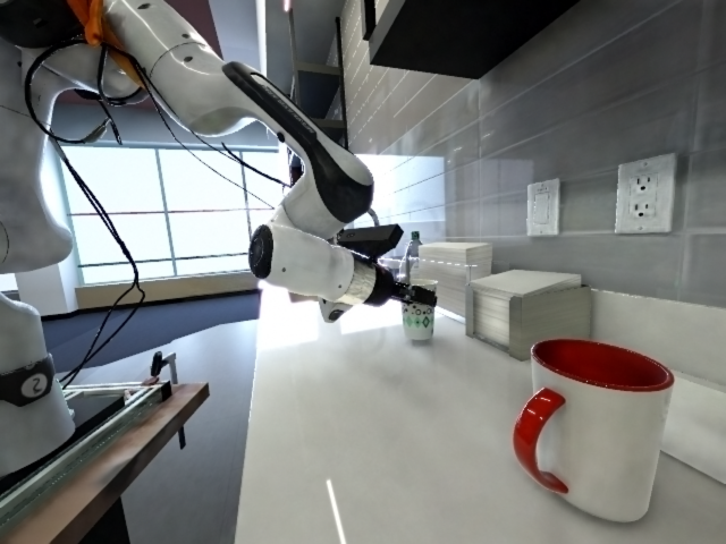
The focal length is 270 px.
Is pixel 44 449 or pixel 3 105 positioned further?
pixel 44 449

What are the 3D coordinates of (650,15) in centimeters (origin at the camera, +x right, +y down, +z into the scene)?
(41.9, -37.5, 40.0)

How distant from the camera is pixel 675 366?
1.327 ft

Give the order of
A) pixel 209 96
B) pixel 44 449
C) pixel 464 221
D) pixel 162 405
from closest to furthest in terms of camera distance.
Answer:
pixel 209 96, pixel 44 449, pixel 162 405, pixel 464 221

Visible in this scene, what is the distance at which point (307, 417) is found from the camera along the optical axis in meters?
0.351

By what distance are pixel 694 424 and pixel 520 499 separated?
0.778 feet

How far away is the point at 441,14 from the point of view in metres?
0.492

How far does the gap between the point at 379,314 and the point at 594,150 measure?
57.8cm

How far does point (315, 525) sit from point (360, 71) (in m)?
1.819

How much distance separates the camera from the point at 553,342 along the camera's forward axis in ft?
0.877

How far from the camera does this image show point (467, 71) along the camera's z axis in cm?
67.8

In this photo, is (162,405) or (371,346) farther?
(162,405)

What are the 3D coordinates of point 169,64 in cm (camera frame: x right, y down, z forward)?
(-24.5, -26.4, 34.8)

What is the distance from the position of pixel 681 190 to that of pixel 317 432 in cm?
59.3

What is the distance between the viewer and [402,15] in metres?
0.488

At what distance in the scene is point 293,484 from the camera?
0.841ft

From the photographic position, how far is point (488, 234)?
0.739m
